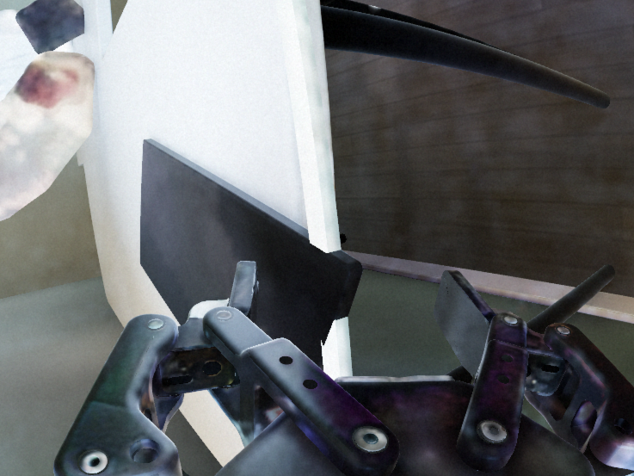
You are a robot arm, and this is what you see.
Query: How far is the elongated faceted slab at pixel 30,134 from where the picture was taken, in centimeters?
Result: about 43.8 cm
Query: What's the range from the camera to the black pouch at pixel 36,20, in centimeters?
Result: about 53.7 cm
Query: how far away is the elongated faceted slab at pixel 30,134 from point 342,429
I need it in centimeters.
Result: about 54.2 cm
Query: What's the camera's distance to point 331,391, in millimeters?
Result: about 81 mm
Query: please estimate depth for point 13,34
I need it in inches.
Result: about 26.8 in
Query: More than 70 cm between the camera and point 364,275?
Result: yep
